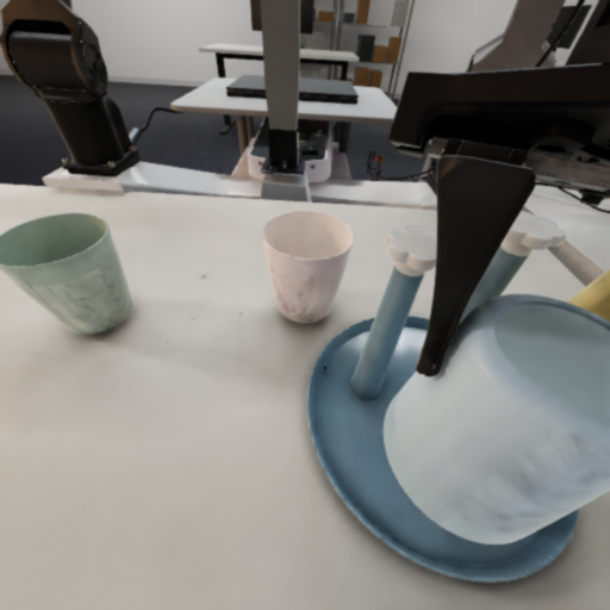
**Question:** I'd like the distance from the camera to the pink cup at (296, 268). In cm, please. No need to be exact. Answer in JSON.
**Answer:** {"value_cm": 22}

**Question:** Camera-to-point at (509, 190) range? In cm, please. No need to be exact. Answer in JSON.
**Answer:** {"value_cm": 7}

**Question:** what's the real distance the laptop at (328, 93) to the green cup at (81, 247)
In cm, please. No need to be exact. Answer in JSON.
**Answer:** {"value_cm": 68}

